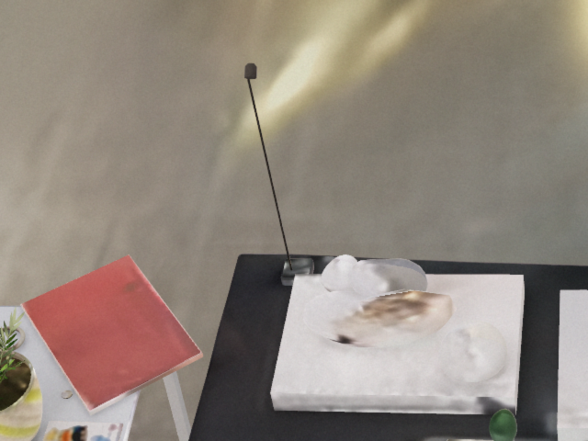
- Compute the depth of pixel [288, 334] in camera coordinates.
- 3.47 meters
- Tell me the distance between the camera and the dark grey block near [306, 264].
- 3.66 meters
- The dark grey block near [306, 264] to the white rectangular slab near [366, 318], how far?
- 0.36 meters
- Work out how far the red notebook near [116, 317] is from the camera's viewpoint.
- 3.59 meters
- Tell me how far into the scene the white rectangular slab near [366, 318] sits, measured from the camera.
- 3.34 meters
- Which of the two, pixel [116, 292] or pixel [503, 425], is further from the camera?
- Pixel [116, 292]
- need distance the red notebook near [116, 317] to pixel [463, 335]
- 0.76 meters
